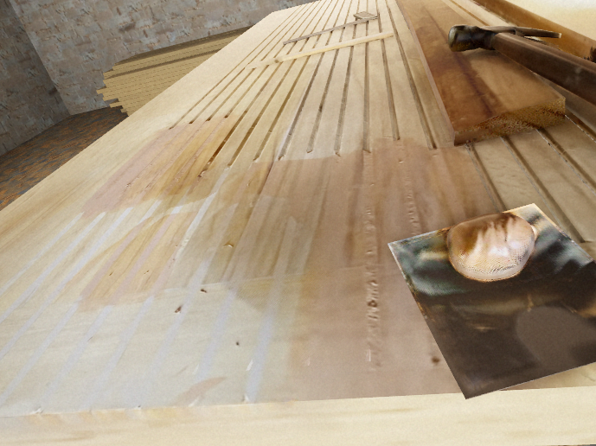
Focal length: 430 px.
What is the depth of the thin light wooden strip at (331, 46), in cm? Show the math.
Physical size ≈ 31.3 cm
Edges: (244, 67), (392, 33)
Size in pixels = √((392 − 244)² + (67 − 33)²) = 152 px
Depth = focal length × physical size / size in pixels = 430 × 31.3 / 152 = 88.5 cm
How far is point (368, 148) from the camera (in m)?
0.426
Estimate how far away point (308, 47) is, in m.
0.977
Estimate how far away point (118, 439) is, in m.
0.226
